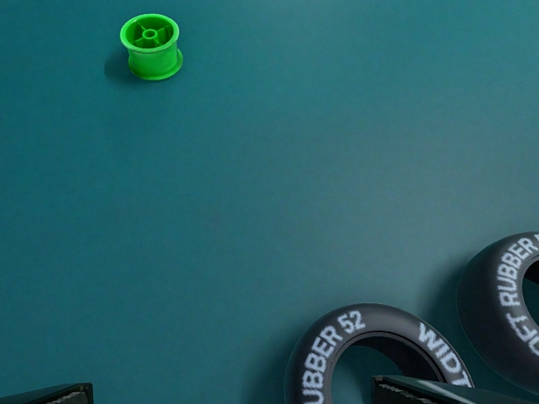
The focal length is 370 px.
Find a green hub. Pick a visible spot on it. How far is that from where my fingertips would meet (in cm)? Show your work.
Where the fingertips would meet: at (235, 398), depth ≈ 6.4 cm
Green hub: at (150, 51), depth ≈ 15.8 cm
Ahead = object depth - fingertip depth = 15.8 - 6.4 = 9.4 cm
Right of the fingertips ≈ -3.8 cm
Down from the fingertips ≈ -10.2 cm
Total distance = sqrt(ahead^2 + right^2 + down^2) = sqrt(9.4^2 + (-3.8)^2 + (-10.2)^2) = 14.4 cm
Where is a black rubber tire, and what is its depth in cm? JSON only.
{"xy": [411, 340], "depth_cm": 9.9}
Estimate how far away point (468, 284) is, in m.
0.117
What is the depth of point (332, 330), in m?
0.100
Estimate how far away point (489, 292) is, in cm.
10.8
